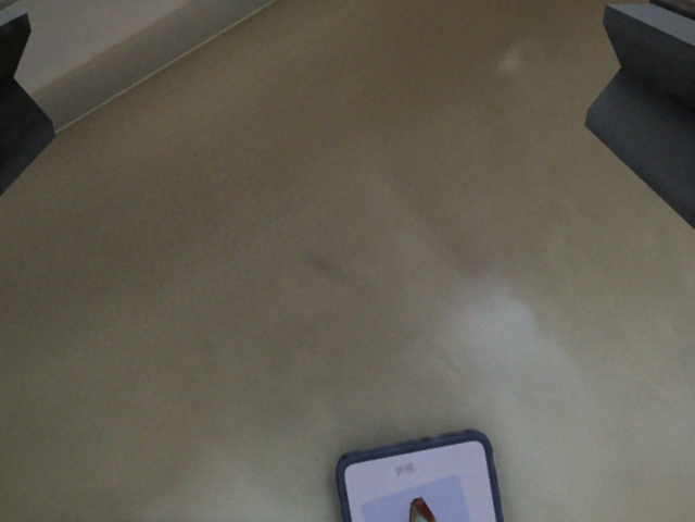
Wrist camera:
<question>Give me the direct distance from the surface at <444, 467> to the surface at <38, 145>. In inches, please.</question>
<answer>10.9 inches</answer>
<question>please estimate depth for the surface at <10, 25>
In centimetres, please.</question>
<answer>9.9 centimetres</answer>
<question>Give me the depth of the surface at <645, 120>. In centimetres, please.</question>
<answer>10.2 centimetres</answer>
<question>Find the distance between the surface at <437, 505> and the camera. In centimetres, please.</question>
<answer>33.7 centimetres</answer>
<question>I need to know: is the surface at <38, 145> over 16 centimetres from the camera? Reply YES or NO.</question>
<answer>NO</answer>
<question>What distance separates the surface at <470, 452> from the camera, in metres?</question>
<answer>0.339 metres</answer>
